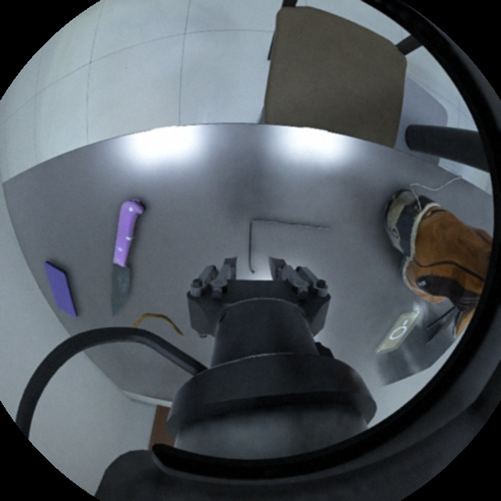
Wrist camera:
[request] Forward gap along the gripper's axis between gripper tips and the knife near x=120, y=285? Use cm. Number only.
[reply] 4.9
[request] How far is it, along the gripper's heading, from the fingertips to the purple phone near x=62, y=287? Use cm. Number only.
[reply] 5.1
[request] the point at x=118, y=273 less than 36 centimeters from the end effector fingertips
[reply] Yes
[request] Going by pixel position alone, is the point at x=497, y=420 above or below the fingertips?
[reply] Below
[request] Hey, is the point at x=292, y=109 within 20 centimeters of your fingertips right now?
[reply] No
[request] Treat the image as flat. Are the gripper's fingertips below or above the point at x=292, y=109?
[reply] Below
